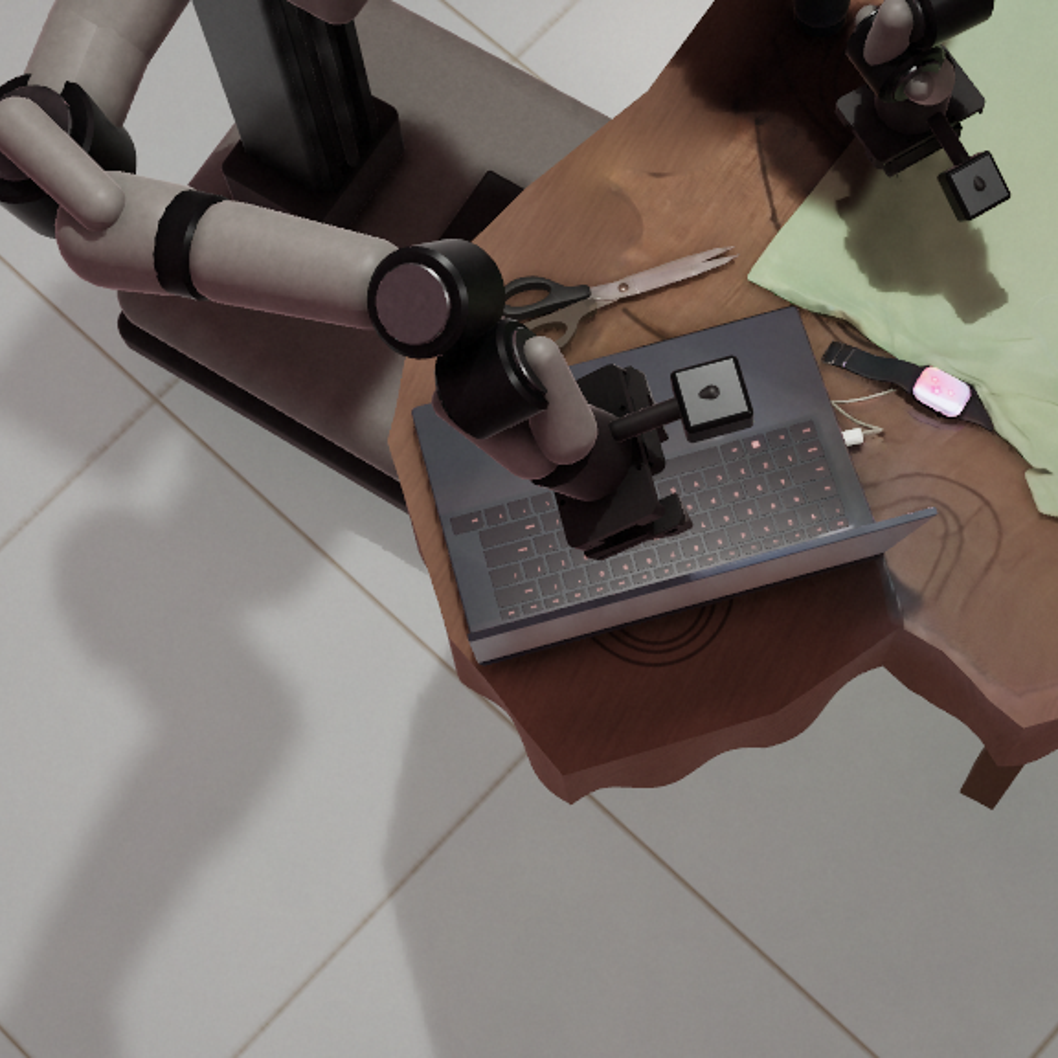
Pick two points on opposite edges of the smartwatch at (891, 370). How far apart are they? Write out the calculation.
Physical size ≈ 14.0 cm
Edges: (832, 342), (987, 416)
Apparent size = sqrt((987 - 832)^2 + (416 - 342)^2) = 172 px
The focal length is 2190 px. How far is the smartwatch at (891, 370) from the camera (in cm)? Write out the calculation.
Distance from the camera = focal length * physical size / apparent size = 2190 * 14.0 / 172 = 178.3 cm
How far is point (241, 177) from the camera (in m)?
2.304
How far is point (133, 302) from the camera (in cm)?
236.9
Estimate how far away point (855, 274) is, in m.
1.812
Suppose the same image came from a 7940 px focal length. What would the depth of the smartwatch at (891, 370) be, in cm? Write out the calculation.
Distance from the camera = focal length * physical size / apparent size = 7940 * 14.0 / 172 = 646.3 cm
